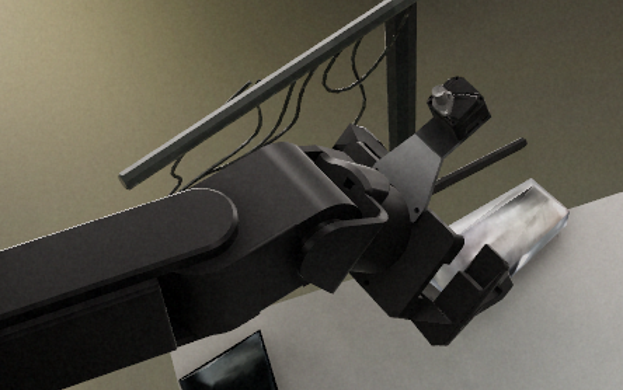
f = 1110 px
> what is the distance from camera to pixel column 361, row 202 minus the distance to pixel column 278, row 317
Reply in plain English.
Looks like -19.3 centimeters.
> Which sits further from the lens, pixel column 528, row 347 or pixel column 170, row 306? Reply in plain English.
Looks like pixel column 528, row 347.
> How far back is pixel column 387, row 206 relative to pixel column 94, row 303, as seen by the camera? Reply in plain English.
Pixel column 387, row 206 sits 9.9 centimeters further back.
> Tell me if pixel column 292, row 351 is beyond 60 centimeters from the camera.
Yes.
